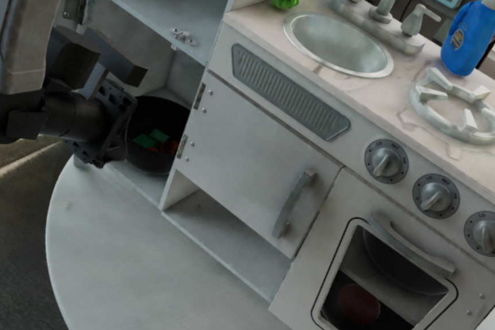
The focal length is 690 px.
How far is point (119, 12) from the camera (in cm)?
114.9
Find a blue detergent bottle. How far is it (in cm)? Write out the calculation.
Pixel: (479, 27)
Endpoints: (450, 72), (484, 5)
Apparent size = sqrt((484 - 450)**2 + (72 - 5)**2) = 75 px
Physical size ~ 10.2 cm
Distance from the camera = focal length * physical size / apparent size = 690 * 10.2 / 75 = 93.8 cm
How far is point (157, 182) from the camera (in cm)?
118.7
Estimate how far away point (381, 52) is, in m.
0.982
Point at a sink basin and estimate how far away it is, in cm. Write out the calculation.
Pixel: (331, 42)
Endpoints: (284, 18), (392, 72)
Apparent size = sqrt((392 - 284)**2 + (72 - 18)**2) = 121 px
Physical size ~ 16.6 cm
Distance from the camera = focal length * physical size / apparent size = 690 * 16.6 / 121 = 94.7 cm
